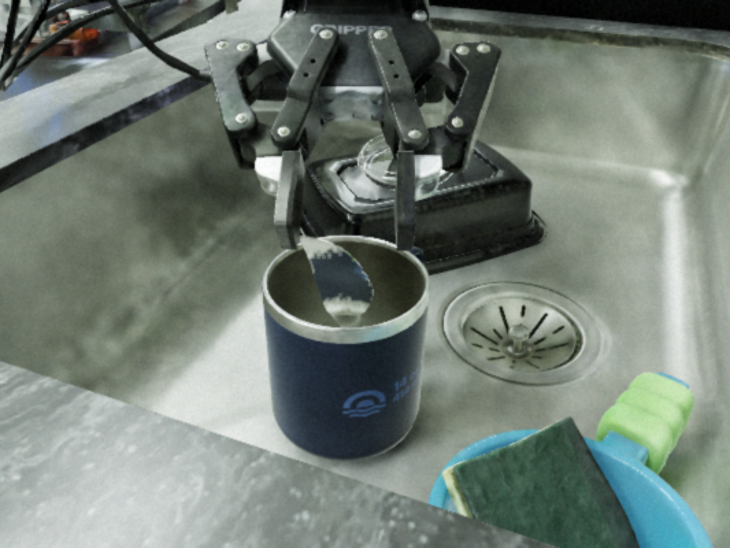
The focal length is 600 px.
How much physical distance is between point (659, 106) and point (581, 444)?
423mm

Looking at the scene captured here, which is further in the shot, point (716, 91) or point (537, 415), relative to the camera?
point (716, 91)

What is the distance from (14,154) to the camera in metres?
0.337

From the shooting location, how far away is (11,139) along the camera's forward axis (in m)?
0.355

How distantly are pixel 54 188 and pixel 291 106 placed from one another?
7.29 inches

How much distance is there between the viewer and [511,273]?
499 mm

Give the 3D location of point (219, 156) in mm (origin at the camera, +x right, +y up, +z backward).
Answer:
(-123, 99, -512)

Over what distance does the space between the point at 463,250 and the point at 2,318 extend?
33.7cm

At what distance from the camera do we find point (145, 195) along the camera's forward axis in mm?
437

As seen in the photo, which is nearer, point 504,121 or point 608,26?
point 608,26

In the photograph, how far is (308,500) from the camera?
0.515 ft

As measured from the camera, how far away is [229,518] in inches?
6.03

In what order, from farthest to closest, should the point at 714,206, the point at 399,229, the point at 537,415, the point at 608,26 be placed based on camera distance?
the point at 608,26, the point at 714,206, the point at 537,415, the point at 399,229

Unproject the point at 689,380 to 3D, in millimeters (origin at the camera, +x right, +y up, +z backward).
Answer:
(208, -68, -381)

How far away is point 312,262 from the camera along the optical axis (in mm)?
205

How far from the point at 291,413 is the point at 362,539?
18.4 cm

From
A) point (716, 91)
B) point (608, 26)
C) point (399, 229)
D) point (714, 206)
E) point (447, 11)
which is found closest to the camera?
point (399, 229)

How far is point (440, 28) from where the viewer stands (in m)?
0.608

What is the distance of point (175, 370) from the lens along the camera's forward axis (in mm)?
398

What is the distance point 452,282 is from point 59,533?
37.3 cm

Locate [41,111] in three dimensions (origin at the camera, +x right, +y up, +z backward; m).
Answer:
(-0.209, 0.105, -0.392)

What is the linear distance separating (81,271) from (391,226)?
0.734 feet

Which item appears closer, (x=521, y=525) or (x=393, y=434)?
(x=521, y=525)
